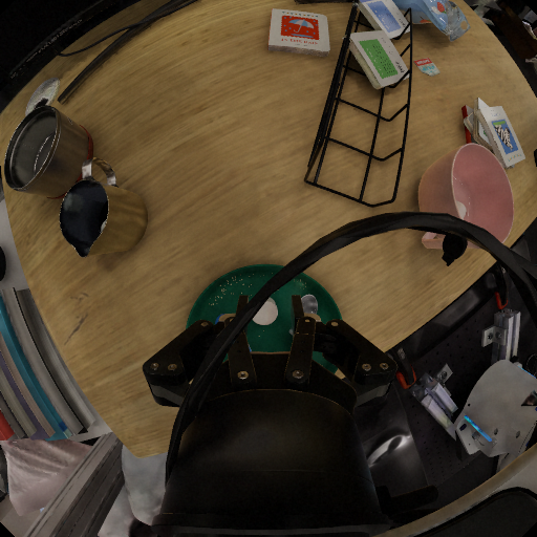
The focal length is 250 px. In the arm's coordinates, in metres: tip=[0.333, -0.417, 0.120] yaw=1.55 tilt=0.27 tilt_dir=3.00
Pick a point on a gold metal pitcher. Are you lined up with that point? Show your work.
Gold metal pitcher: at (84, 232)
Going straight down, the gripper lands at: (267, 291)
Offset right in the picture ≈ -0.217 m
Offset up in the picture ≈ 0.072 m
Picture right, in the arm's axes = (cos(yaw), sin(yaw)) = (cos(1.55), sin(1.55)) = (0.021, 1.000)
Picture up, in the arm's axes = (-sin(yaw), cos(yaw)) = (-1.000, 0.021)
Move = offset right × picture right + offset up × picture up = -0.217 × (0.021, 1.000) + 0.072 × (-1.000, 0.021) = (-0.077, -0.215) m
Goal = tip + move = (0.333, -0.417) + (-0.077, -0.215) = (0.256, -0.632) m
Distance to move = √((-0.077)² + (-0.215)²) = 0.228 m
Lined up (within 0.02 m)? 0.228 ≥ 0.02, so no
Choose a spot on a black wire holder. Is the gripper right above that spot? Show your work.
Black wire holder: at (323, 132)
Going straight down, the gripper lands at: (267, 291)
Offset right in the picture ≈ 0.041 m
Offset up in the picture ≈ 0.141 m
Picture right, in the arm's axes = (cos(yaw), sin(yaw)) = (cos(1.55), sin(1.55)) = (0.021, 1.000)
Picture up, in the arm's axes = (-sin(yaw), cos(yaw)) = (-1.000, 0.021)
Move = offset right × picture right + offset up × picture up = 0.041 × (0.021, 1.000) + 0.141 × (-1.000, 0.021) = (-0.140, 0.044) m
Goal = tip + move = (0.333, -0.417) + (-0.140, 0.044) = (0.193, -0.373) m
Distance to move = √((-0.140)² + 0.044²) = 0.147 m
Lined up (within 0.02 m)? 0.147 ≥ 0.02, so no
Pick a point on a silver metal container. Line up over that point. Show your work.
Silver metal container: at (63, 144)
Going straight down, the gripper lands at: (267, 291)
Offset right in the picture ≈ -0.242 m
Offset up in the picture ≈ 0.177 m
Picture right, in the arm's axes = (cos(yaw), sin(yaw)) = (cos(1.55), sin(1.55)) = (0.021, 1.000)
Picture up, in the arm's axes = (-sin(yaw), cos(yaw)) = (-1.000, 0.021)
Move = offset right × picture right + offset up × picture up = -0.242 × (0.021, 1.000) + 0.177 × (-1.000, 0.021) = (-0.182, -0.238) m
Goal = tip + move = (0.333, -0.417) + (-0.182, -0.238) = (0.151, -0.655) m
Distance to move = √((-0.182)² + (-0.238)²) = 0.300 m
Lined up to begin with (within 0.02 m)? 0.300 ≥ 0.02, so no
